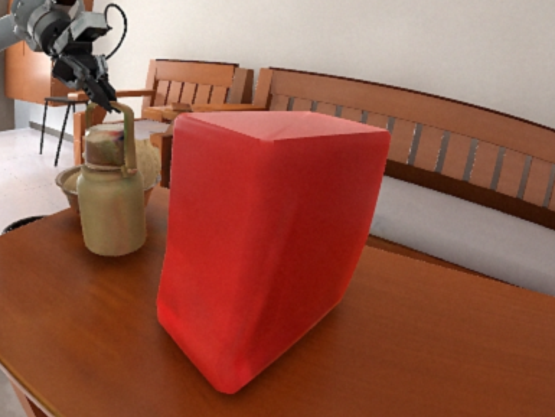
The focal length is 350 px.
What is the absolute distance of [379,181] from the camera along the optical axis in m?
0.412

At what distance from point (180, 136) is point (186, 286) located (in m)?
0.144

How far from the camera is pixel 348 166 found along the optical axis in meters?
0.327

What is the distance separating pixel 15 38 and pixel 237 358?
931 millimetres

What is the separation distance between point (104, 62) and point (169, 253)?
0.324m

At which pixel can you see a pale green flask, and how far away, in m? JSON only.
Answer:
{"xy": [108, 195], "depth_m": 0.439}

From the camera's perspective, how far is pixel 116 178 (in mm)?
445

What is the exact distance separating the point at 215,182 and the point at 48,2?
461 mm

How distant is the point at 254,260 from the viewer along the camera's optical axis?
0.261 meters

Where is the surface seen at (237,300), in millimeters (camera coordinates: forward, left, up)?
(276, 32, -75)

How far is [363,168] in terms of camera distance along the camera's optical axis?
0.359 metres

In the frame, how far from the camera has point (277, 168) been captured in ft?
0.786

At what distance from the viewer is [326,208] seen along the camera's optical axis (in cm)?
32.1

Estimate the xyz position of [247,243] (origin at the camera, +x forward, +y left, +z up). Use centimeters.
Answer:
(25.3, 2.2, -2.5)

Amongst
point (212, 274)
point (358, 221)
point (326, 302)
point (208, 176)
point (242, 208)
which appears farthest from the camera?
point (326, 302)

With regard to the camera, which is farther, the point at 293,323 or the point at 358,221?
the point at 358,221

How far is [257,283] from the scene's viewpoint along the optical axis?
278 mm

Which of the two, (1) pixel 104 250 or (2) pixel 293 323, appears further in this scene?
(1) pixel 104 250
